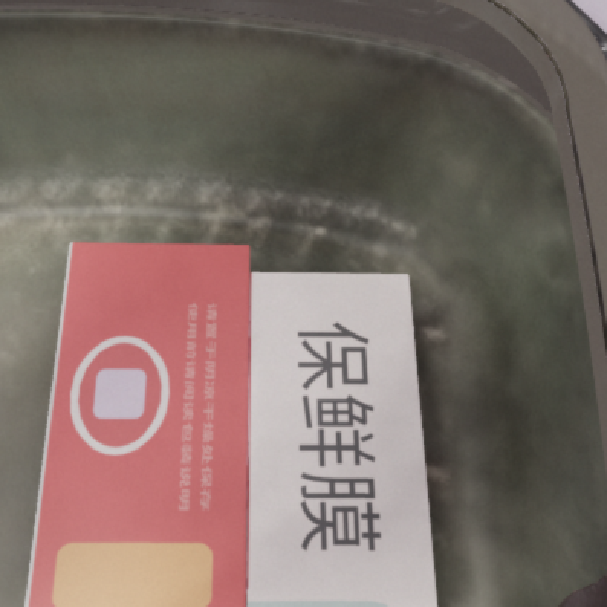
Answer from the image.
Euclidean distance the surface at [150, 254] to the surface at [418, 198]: 9.3 centimetres
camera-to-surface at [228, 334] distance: 20.1 centimetres
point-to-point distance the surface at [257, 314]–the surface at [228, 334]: 1.0 centimetres
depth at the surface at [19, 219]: 25.4 centimetres
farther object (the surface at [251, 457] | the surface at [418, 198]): the surface at [418, 198]
